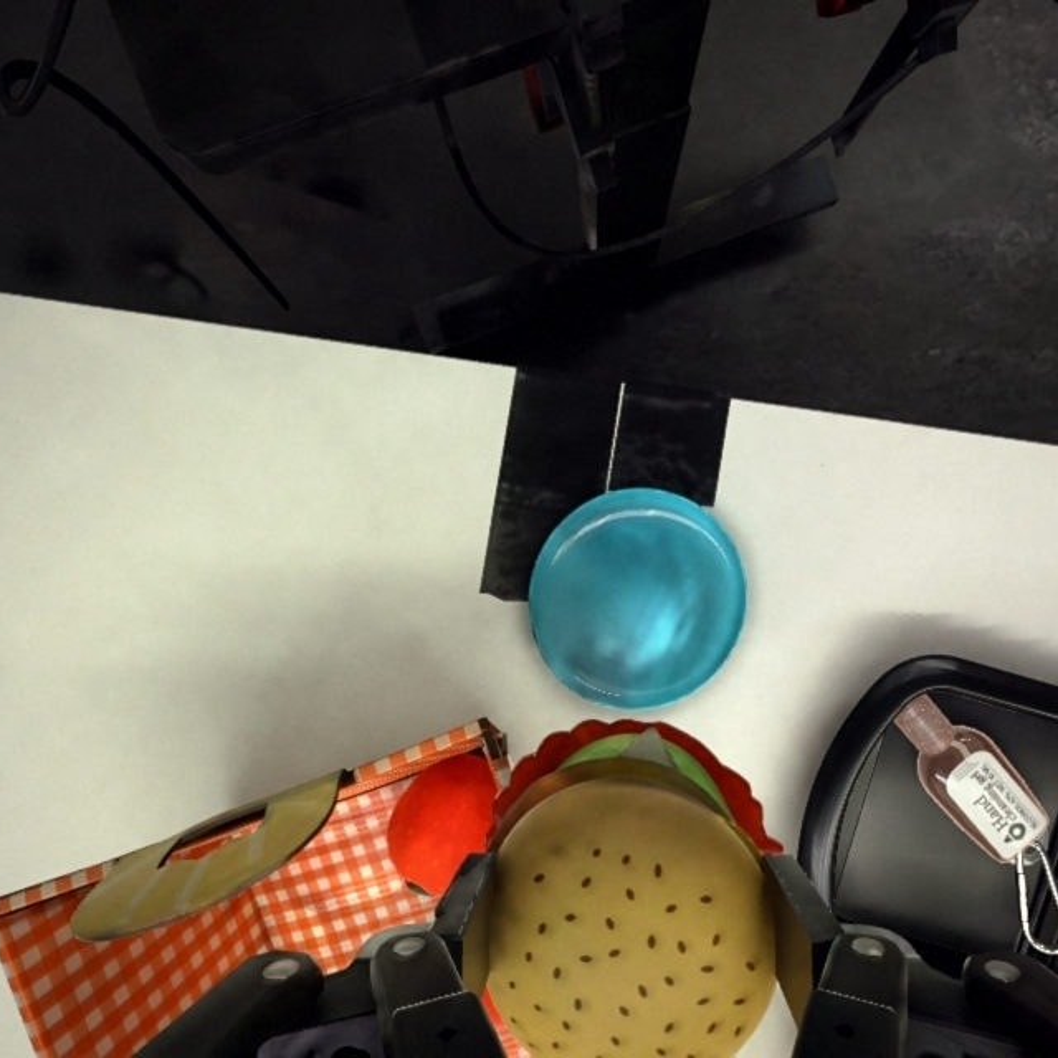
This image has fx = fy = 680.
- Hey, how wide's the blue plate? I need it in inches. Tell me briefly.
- The real-world width of the blue plate is close to 3.9 in.
